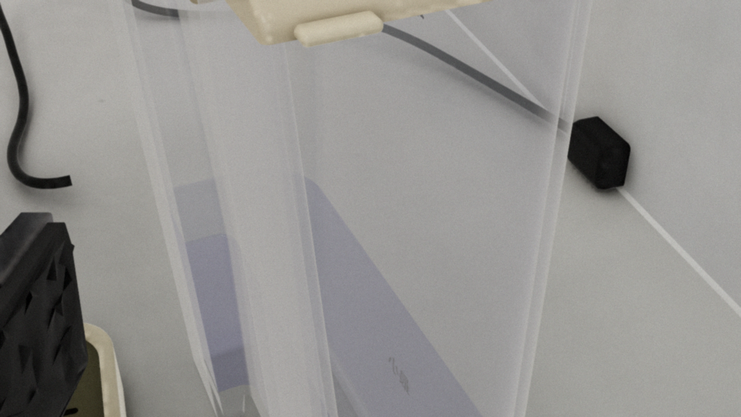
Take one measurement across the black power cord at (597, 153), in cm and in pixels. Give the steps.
Actual size ≈ 3.0 cm
Opposite edges: (580, 171), (617, 134)
Size in the image = √((617 − 580)² + (171 − 134)²) = 52 px
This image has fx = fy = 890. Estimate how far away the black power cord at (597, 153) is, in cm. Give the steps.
Distance = focal length × actual size / size in the image = 890 × 3.0 / 52 = 51.3 cm
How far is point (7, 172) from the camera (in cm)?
51.8
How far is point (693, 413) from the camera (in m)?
0.373
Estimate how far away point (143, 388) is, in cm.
38.4
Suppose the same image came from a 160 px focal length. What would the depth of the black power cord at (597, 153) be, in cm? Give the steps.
Distance = focal length × actual size / size in the image = 160 × 3.0 / 52 = 9.2 cm
